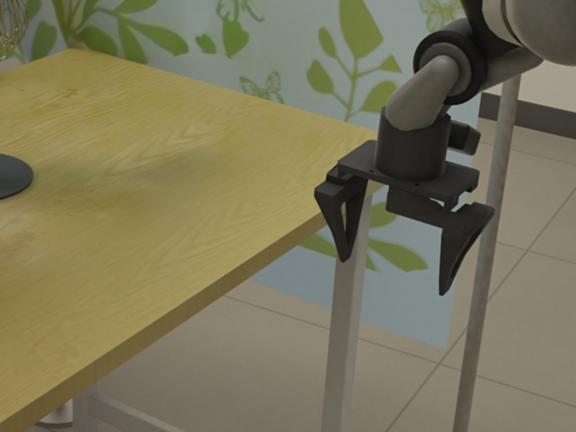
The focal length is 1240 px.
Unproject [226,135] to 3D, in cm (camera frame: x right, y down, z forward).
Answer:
(-8.1, -10.5, 163.4)

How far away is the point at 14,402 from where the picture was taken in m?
1.07

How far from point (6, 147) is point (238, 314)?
3.875ft

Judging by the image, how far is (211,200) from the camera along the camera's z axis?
1.45m

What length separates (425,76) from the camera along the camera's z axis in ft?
3.04

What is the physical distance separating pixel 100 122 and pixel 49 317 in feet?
1.66

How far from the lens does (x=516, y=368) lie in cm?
254.8

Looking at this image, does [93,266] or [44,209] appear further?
[44,209]

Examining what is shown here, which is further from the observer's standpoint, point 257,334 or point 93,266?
point 257,334

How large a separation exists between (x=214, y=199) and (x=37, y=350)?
0.37m

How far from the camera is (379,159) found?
0.99 m

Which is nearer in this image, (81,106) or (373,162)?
(373,162)

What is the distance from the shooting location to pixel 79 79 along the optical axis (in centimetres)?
179.0

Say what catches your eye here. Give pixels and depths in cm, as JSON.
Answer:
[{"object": "silver whisk", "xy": [4, 55], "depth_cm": 139.4}]

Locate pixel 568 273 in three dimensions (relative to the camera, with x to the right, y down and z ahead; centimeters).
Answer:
(66.2, 13.6, 293.6)

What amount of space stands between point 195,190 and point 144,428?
692mm

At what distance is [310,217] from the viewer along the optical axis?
56.21 inches

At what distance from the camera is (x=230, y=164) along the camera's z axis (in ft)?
5.09
